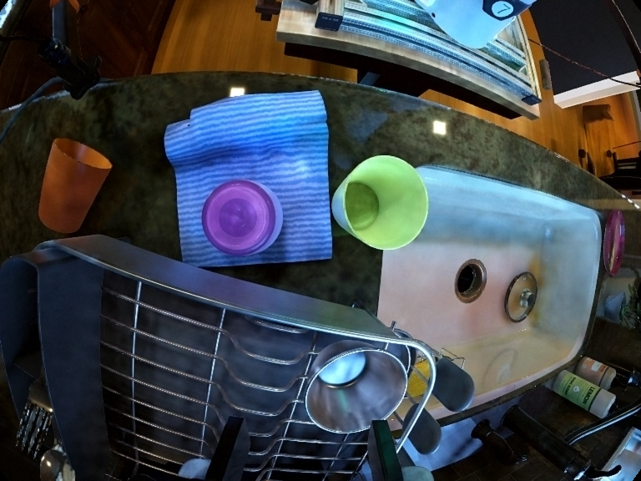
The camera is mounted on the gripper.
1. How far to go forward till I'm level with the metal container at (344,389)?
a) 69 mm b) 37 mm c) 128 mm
c
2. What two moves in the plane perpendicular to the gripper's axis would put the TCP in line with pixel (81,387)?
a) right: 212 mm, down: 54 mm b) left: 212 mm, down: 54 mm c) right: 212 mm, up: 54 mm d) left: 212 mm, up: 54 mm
b
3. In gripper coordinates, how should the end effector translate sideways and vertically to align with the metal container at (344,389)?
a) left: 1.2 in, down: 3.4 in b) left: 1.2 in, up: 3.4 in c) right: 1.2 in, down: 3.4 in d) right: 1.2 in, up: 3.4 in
c
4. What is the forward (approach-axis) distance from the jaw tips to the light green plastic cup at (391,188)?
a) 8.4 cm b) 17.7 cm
b
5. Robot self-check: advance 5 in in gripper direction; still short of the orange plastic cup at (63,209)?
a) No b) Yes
a
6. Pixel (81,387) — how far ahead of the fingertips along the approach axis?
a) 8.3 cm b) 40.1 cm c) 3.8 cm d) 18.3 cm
c
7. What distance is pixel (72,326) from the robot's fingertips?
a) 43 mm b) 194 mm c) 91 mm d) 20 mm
b
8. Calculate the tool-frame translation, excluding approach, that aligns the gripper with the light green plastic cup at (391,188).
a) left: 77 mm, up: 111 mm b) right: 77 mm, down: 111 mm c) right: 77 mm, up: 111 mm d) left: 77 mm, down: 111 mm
c
